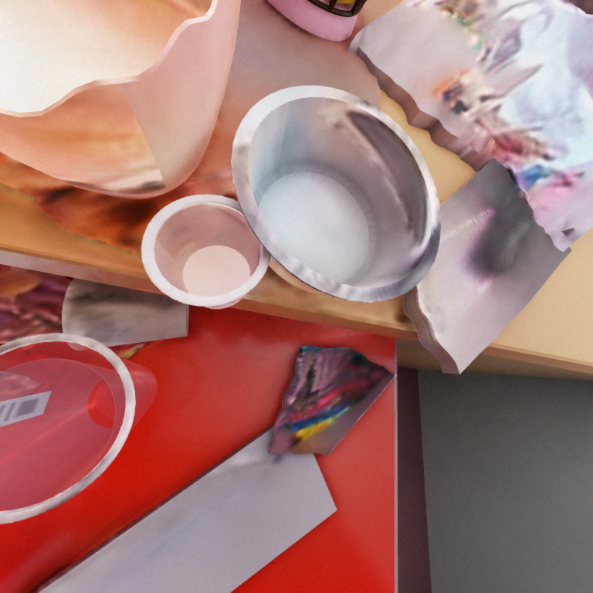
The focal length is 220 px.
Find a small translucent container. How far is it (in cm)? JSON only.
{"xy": [202, 252], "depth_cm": 14.8}
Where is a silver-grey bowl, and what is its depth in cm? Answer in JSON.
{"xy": [350, 232], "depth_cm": 18.0}
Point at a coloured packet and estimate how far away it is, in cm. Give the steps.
Location: (347, 392)
Edge pixels: (317, 453), (351, 349)
Size in the image = sqrt((351 - 317)**2 + (453 - 349)**2) = 109 px
Actual size ~ 12.5 cm
Depth = focal length * actual size / size in the image = 220 * 12.5 / 109 = 25.2 cm
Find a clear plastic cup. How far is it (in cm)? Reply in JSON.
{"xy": [69, 368], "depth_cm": 17.2}
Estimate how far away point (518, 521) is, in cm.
68.9
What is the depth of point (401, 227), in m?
0.163
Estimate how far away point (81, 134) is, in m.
0.072
